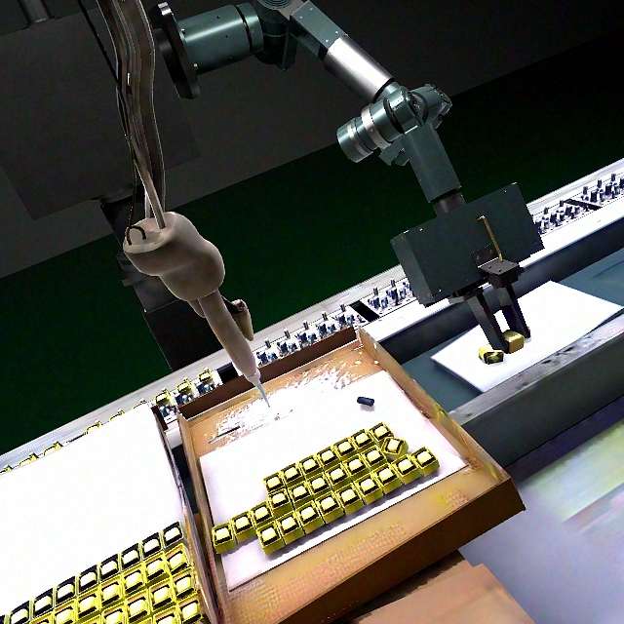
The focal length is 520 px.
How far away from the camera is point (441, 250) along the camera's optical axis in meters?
0.563

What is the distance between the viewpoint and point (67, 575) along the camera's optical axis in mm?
509

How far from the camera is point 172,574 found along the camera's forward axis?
1.541 ft

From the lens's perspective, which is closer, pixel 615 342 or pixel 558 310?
pixel 615 342

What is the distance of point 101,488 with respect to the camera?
0.590 meters

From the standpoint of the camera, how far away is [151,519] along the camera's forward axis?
53.8cm

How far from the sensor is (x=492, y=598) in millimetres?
425

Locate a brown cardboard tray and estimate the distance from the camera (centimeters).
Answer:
(476, 499), 46.3 centimeters

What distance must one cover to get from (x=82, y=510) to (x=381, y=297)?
510 millimetres

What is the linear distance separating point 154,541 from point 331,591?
18.0 cm

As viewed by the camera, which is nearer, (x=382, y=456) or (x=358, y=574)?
(x=358, y=574)

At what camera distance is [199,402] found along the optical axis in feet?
2.348

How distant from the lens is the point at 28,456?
76.2cm

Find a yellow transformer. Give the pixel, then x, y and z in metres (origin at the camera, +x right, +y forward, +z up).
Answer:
[331, 512], at (0.019, 0.507, -0.196)

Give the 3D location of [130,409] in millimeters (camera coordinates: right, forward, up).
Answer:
(-278, 793, -149)

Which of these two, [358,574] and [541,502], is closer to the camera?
[358,574]

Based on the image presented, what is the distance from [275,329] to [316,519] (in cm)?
41.2

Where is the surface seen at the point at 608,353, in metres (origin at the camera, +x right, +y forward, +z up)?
(0.378, 0.660, -0.053)

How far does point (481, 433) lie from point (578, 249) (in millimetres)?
414
